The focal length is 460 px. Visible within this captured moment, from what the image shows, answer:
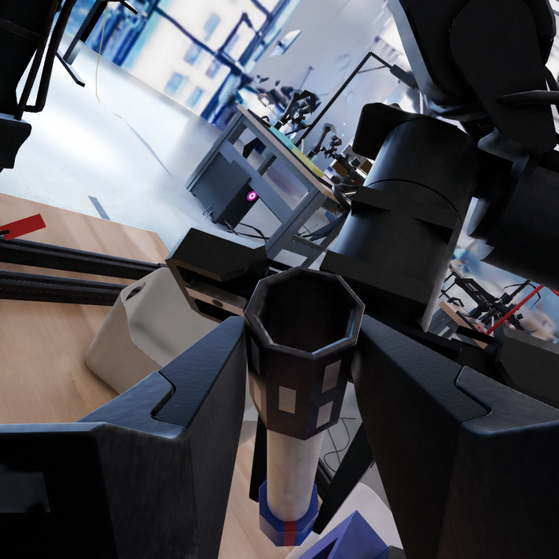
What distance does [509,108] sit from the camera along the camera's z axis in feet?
0.69

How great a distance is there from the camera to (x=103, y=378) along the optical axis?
0.44 metres

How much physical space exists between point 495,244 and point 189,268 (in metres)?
0.15

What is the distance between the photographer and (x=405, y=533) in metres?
0.08

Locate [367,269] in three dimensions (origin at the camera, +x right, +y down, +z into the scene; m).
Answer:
(0.038, -0.004, 0.201)

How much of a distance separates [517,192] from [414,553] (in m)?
0.20

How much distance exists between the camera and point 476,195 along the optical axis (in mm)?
273

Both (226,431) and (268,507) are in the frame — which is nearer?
(226,431)

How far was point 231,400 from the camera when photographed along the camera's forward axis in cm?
8.2

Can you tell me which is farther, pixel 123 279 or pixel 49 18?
pixel 123 279

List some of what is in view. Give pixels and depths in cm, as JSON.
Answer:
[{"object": "sleeve", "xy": [294, 379], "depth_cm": 8.8}]

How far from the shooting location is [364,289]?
0.20m

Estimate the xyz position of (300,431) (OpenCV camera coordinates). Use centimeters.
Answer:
(0.5, 3.4, 10.4)

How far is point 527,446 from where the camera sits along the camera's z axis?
0.04m

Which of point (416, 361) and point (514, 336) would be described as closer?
point (416, 361)

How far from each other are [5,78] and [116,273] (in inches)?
12.11

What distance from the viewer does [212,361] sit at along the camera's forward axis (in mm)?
77

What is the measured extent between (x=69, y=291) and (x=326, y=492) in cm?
39.7
